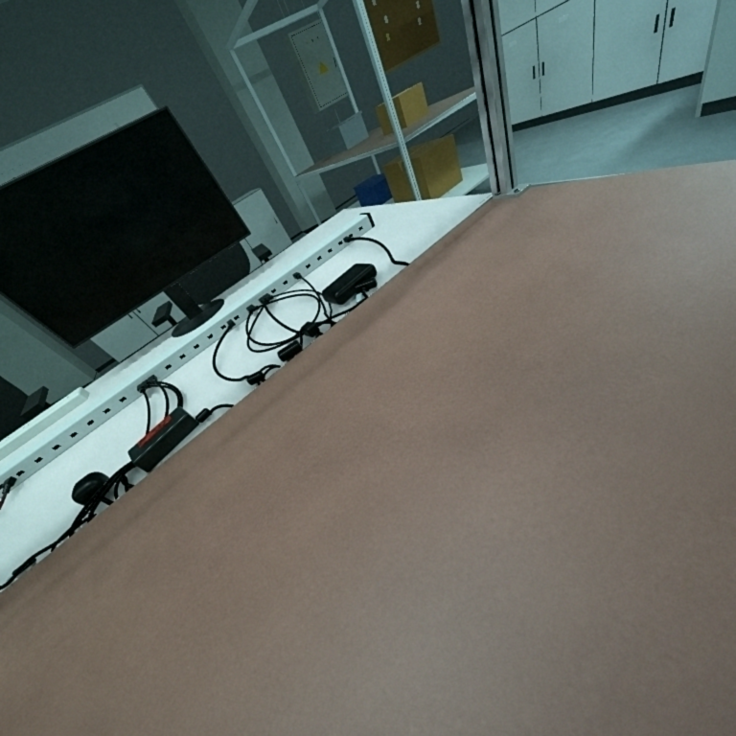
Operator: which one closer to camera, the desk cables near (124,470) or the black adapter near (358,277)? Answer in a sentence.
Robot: I'd say the desk cables.
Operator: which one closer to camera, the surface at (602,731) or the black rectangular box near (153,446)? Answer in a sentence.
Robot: I'd say the surface at (602,731).
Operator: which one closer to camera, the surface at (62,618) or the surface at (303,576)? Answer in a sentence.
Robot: I'd say the surface at (303,576).
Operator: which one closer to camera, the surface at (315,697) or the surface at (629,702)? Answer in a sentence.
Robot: I'd say the surface at (629,702).
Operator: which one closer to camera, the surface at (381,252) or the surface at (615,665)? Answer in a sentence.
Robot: I'd say the surface at (615,665).
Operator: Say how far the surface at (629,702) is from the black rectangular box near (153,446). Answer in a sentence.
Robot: They're about 591 millimetres apart.
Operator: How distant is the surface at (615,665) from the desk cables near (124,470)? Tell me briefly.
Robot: Straight line: 634 millimetres.
